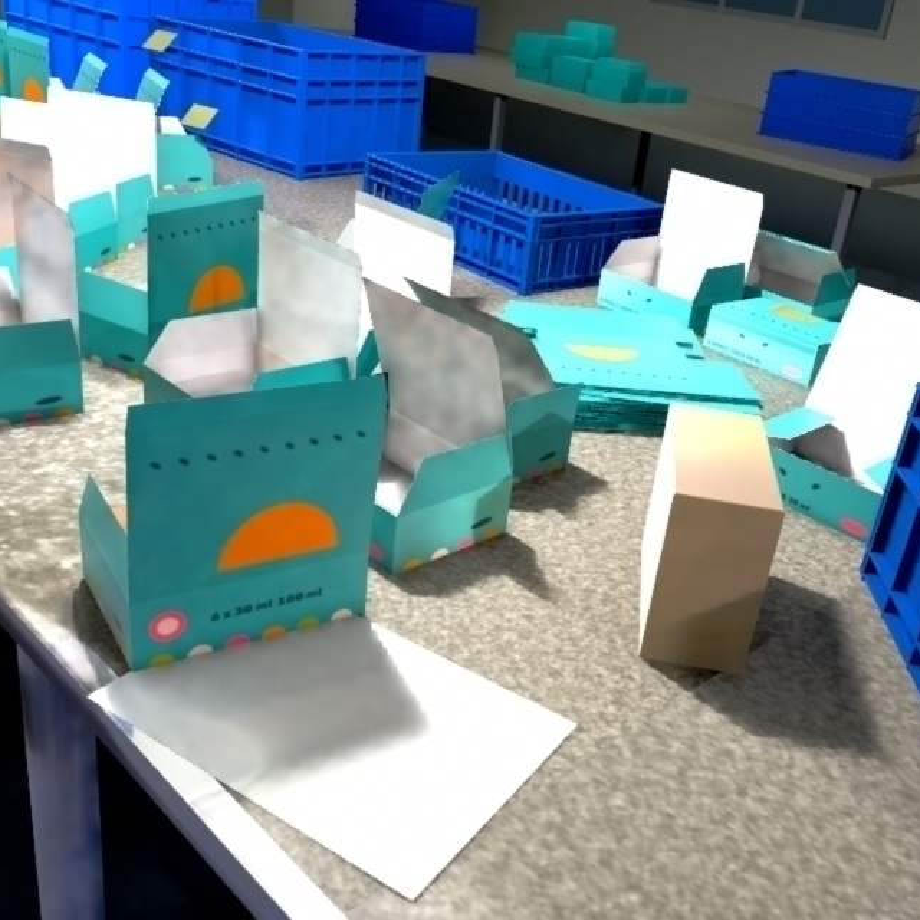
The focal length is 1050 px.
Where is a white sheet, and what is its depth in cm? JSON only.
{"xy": [397, 787], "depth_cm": 72.1}
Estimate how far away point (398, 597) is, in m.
0.930
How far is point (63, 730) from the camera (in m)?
0.957
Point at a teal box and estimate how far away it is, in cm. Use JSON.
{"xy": [237, 519], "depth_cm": 77.9}
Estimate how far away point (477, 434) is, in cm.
104.1
